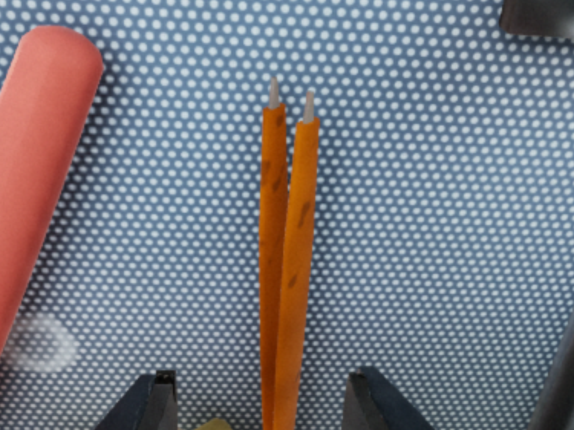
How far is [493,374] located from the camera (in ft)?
0.451

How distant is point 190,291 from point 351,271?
32mm

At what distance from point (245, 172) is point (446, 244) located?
41 millimetres

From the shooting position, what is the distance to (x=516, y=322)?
0.129 m

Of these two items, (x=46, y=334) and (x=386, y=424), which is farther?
(x=46, y=334)

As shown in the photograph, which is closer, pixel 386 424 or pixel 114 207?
pixel 386 424

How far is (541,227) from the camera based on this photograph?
0.117 metres

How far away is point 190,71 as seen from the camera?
0.098 meters

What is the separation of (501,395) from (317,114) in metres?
0.082

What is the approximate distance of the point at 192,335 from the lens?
12.9cm

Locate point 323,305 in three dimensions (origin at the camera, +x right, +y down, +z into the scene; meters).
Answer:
(0.007, 0.018, 0.125)

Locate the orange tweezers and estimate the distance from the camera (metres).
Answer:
(279, 248), 0.113 metres

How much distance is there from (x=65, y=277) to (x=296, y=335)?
4.6 cm

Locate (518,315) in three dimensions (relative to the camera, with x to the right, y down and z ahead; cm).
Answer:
(4.8, 2.1, 12.9)

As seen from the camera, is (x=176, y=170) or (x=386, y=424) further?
(x=176, y=170)

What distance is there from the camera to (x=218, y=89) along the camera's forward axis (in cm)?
10.0

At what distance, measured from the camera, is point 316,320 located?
12.7 cm

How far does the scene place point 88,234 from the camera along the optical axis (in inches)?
4.51
